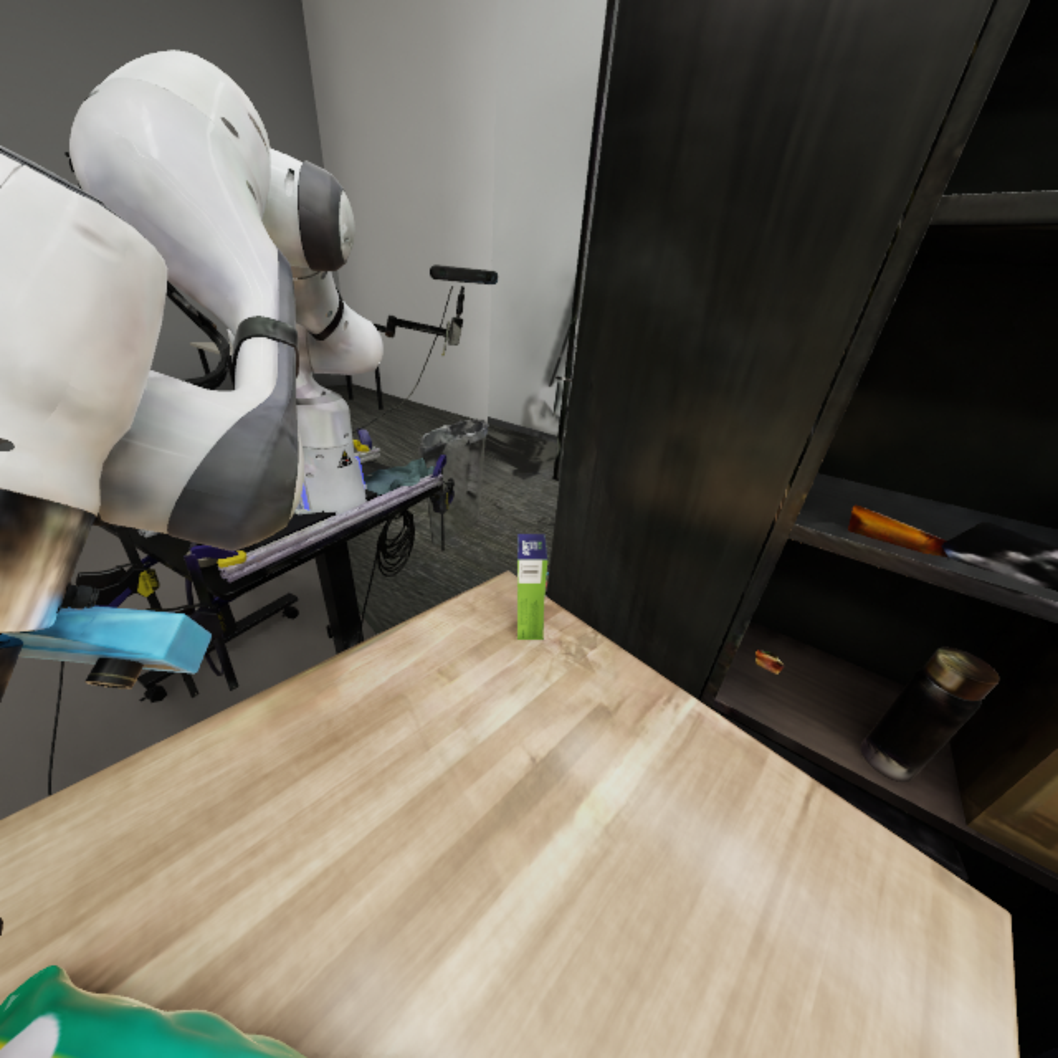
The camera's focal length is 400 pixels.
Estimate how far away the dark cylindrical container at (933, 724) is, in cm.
62.6
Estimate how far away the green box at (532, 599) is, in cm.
53.7
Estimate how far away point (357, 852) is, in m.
0.32
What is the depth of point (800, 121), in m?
0.44
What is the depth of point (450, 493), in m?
1.24
